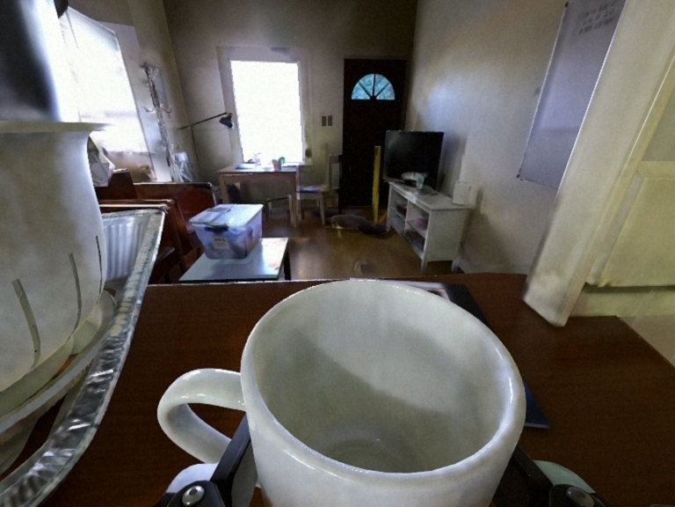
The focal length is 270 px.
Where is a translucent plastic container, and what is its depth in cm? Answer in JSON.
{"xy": [221, 232], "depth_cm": 165.2}
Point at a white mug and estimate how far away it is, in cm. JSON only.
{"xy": [352, 426], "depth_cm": 14.8}
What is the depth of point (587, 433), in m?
0.158
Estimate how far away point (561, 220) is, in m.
0.231
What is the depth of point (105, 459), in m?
0.145
